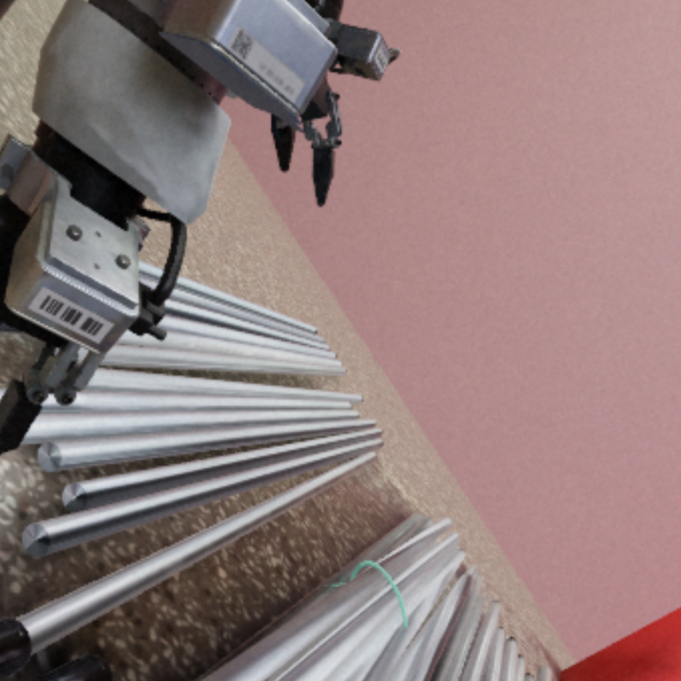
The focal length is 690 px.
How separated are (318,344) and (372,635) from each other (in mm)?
873

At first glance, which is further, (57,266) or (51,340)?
(51,340)

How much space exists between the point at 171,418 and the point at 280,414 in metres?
0.299

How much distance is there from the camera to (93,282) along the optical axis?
9.14 inches

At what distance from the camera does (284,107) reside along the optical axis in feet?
0.768

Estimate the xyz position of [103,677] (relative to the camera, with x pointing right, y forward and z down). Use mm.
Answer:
(-125, 325, 178)

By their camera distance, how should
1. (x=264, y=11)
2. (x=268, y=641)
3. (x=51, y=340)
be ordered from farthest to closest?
1. (x=268, y=641)
2. (x=51, y=340)
3. (x=264, y=11)

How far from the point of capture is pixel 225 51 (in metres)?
0.217

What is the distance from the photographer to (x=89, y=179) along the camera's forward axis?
0.894ft

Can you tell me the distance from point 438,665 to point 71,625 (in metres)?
0.544

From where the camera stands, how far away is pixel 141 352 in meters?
0.663

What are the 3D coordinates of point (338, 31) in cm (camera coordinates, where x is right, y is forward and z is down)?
(-0.9, 70.5, -27.9)

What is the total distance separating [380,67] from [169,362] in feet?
1.141

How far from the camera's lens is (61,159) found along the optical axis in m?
0.270

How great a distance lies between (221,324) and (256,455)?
0.944ft

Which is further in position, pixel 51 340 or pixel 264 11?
pixel 51 340

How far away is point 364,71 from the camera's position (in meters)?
0.717

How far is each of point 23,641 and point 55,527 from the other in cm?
9.4

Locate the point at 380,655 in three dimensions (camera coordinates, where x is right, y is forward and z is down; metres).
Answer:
(0.035, 0.576, 0.277)

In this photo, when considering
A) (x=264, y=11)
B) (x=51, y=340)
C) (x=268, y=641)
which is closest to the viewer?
(x=264, y=11)

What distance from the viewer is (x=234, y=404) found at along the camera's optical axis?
0.793m

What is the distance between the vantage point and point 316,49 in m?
0.231
